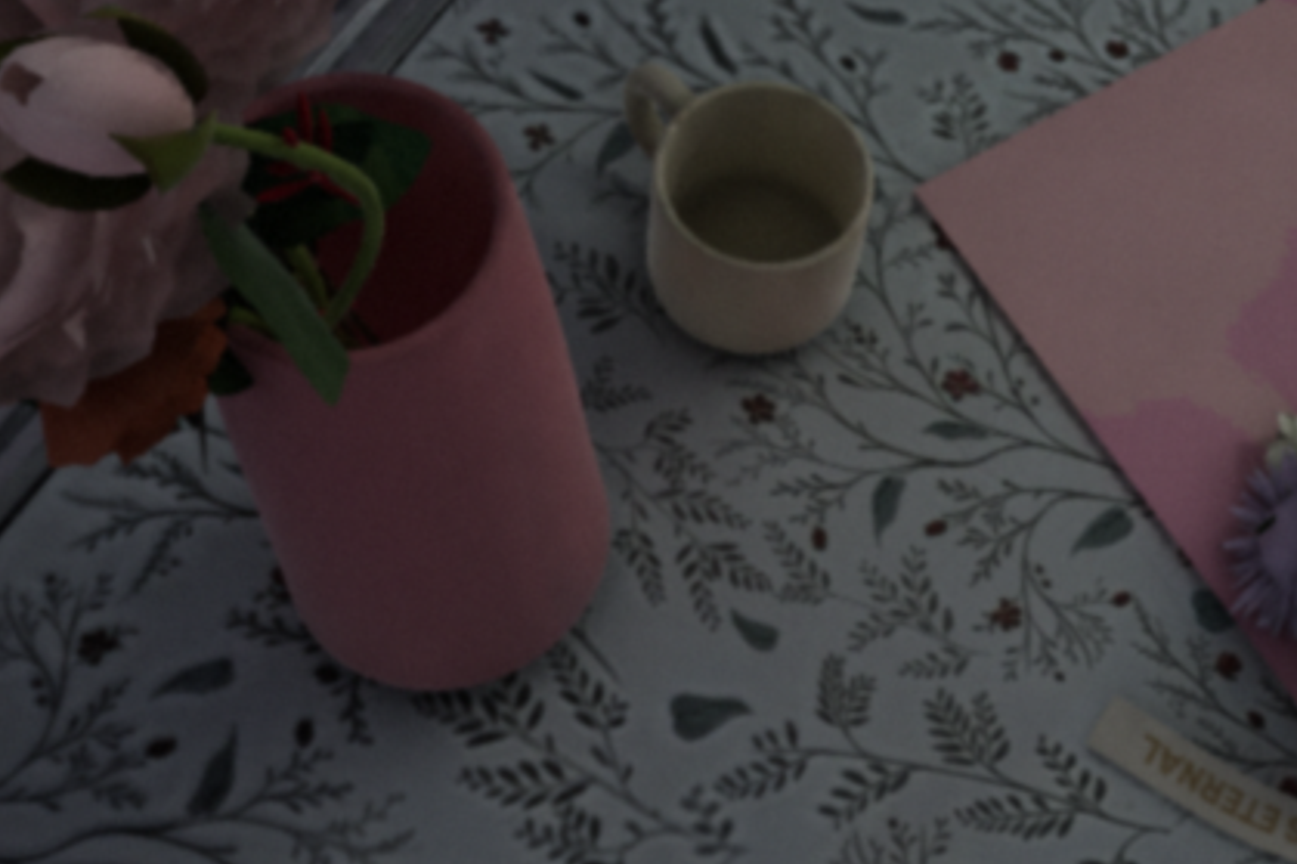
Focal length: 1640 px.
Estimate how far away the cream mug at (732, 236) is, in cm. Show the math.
Physical size ≈ 11.5 cm
Edges: (716, 346), (757, 80)
Size in pixels = √((757 − 716)² + (346 − 80)²) = 269 px
Depth = focal length × physical size ÷ size in pixels = 1640 × 11.5 ÷ 269 = 70.1 cm
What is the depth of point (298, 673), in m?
0.64
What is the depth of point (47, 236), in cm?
27.0
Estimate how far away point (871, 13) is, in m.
0.81
